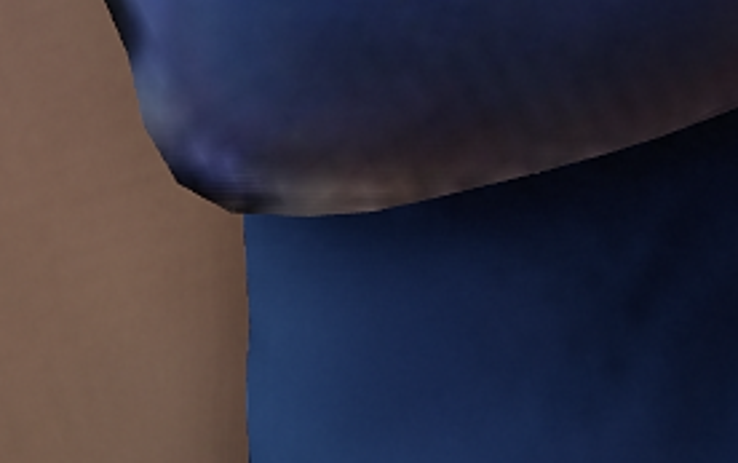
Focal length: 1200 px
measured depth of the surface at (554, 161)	104 millimetres
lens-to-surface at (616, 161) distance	123 millimetres
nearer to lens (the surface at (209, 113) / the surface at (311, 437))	the surface at (209, 113)
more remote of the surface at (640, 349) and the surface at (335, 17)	the surface at (640, 349)
